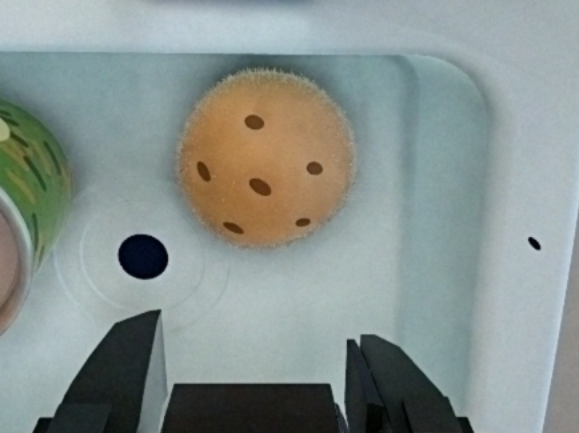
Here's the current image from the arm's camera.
- the orange-brown cookie near [291, 149] depth estimate: 0.209 meters.
- the spot at [531, 241] depth estimate: 0.194 meters.
- the spot at [210, 407] depth estimate: 0.106 meters.
- the spot at [8, 196] depth estimate: 0.179 meters.
- the spot at [92, 272] depth estimate: 0.256 meters.
